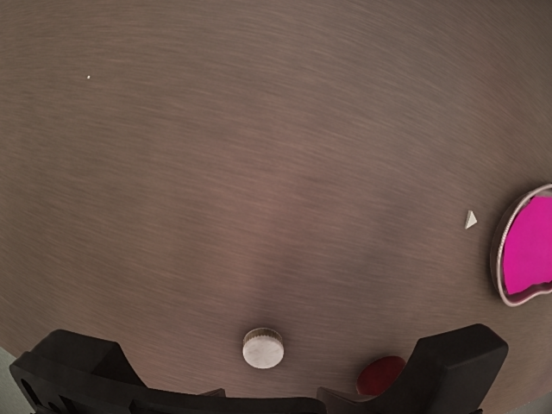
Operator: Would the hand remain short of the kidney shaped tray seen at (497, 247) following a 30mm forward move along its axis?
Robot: yes
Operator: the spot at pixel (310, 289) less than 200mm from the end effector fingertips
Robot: yes
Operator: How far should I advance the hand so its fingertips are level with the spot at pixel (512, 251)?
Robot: 68mm
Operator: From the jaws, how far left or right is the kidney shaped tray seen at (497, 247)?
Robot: right: 200mm
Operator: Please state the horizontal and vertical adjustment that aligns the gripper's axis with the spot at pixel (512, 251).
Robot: right: 241mm, then up: 50mm
